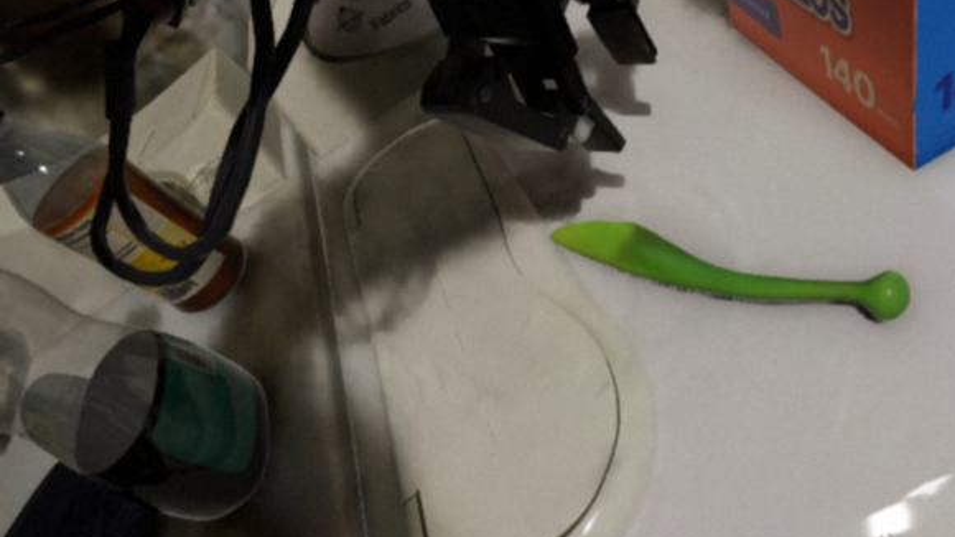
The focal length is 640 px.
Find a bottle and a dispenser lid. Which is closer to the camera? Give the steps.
Bottle: pixel (190, 435), depth ≈ 33.3 cm
Dispenser lid: pixel (433, 290), depth ≈ 36.8 cm
Comparison: 33.3 < 36.8
Closer to the camera: bottle
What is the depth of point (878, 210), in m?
0.284
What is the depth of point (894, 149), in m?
0.291
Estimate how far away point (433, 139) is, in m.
0.453
